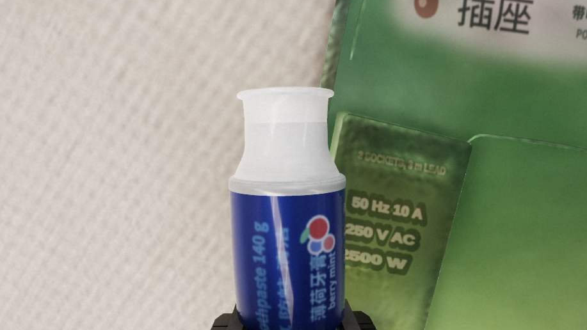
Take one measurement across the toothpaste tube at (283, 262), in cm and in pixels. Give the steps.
Actual span: about 3.5 cm
Edge pixels: (232, 263), (344, 261)
Span in the image = sqrt((344 - 232)^2 + (263 - 261)^2) = 112 px
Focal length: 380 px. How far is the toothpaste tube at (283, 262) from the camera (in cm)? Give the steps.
Distance from the camera = focal length * actual span / span in the image = 380 * 3.5 / 112 = 11.9 cm
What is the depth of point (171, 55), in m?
0.216
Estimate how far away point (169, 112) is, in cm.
22.2
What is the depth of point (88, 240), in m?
0.241
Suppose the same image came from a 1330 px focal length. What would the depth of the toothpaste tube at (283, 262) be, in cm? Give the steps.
Distance from the camera = focal length * actual span / span in the image = 1330 * 3.5 / 112 = 41.6 cm
